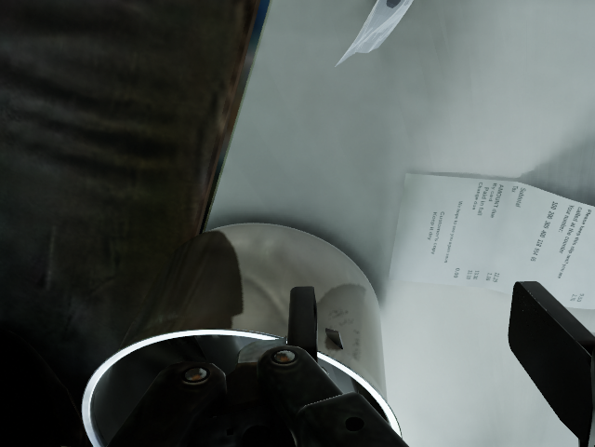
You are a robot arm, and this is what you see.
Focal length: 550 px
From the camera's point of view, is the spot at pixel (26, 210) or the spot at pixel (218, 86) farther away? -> spot at pixel (26, 210)
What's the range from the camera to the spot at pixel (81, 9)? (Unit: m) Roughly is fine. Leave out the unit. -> 0.49
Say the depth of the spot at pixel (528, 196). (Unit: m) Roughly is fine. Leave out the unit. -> 0.31
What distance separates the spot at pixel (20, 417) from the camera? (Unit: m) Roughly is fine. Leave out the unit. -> 0.66
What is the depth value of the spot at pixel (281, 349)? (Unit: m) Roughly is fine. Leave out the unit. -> 0.12
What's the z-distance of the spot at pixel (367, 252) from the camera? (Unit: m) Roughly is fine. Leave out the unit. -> 0.35
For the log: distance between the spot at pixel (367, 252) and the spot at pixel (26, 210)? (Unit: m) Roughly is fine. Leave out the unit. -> 0.45
